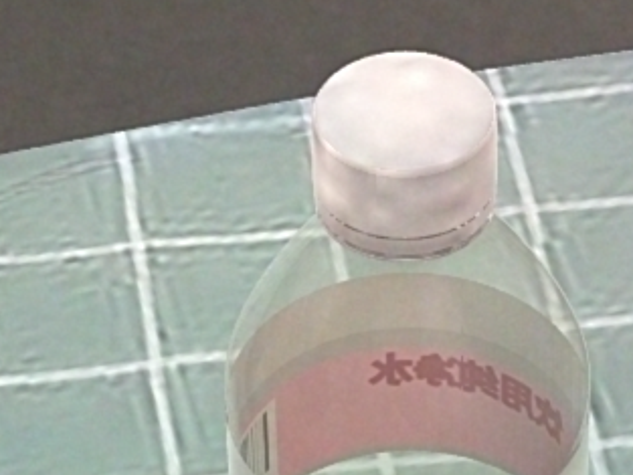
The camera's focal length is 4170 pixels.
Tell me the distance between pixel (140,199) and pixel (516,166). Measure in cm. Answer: 9.2
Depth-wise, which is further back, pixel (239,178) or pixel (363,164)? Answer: pixel (239,178)
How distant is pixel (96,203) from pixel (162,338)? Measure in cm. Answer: 5.0
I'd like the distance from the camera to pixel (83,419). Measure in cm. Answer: 95.3
